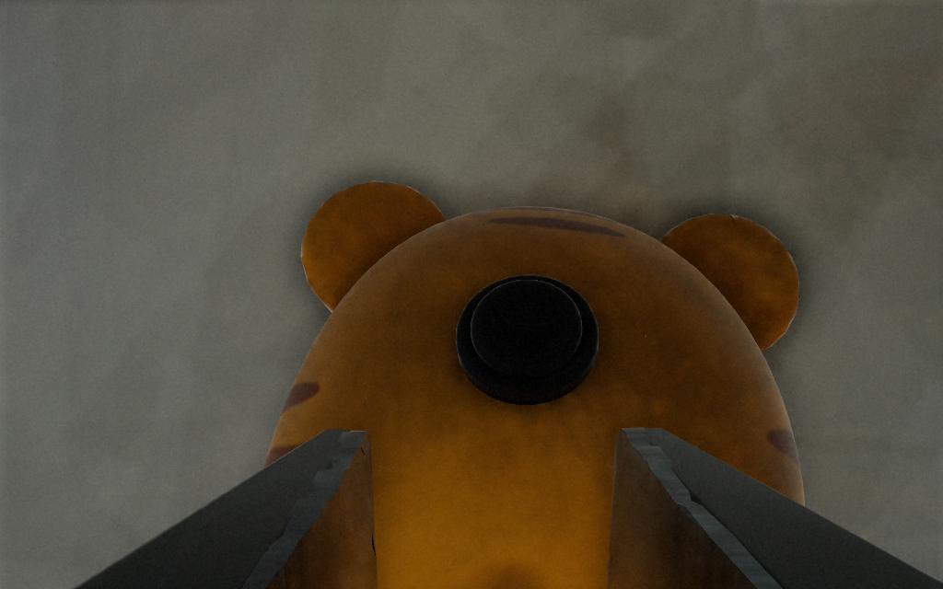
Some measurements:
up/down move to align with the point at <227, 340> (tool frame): Down 2.8 cm
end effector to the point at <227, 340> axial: 7.9 cm
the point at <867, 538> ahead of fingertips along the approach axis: 6.4 cm
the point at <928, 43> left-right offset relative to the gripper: Right 5.7 cm
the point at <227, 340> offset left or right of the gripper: Left 3.7 cm
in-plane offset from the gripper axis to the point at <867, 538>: Right 5.4 cm, then down 5.2 cm
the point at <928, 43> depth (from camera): 14.1 cm
